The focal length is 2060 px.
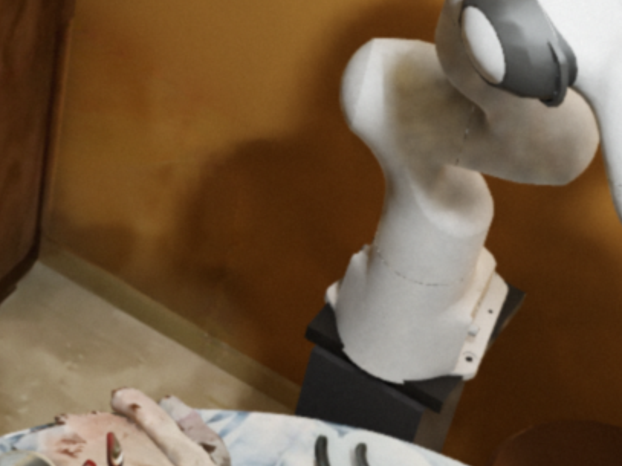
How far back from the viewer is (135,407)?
2.071 metres

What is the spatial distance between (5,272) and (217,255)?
34.3cm

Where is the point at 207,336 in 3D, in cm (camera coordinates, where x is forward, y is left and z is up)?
(307.6, 15.6, -15.6)

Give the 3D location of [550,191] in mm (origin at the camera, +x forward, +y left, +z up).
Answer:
(2568, -299, 51)

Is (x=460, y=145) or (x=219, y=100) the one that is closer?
(x=460, y=145)

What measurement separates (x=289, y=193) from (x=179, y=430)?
0.804 metres

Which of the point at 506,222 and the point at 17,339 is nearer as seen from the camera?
the point at 506,222

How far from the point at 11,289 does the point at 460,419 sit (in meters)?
0.730

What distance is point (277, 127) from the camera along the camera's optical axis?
9.035ft

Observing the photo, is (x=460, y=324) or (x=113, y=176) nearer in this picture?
(x=460, y=324)

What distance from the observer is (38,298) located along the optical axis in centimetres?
312.9

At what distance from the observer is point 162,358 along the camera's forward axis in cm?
308.9

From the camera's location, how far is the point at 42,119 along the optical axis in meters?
2.927

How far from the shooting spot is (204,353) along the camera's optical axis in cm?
309.4

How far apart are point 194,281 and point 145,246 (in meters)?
0.092

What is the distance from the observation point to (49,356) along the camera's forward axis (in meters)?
3.054

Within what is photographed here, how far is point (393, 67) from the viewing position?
1.965 m
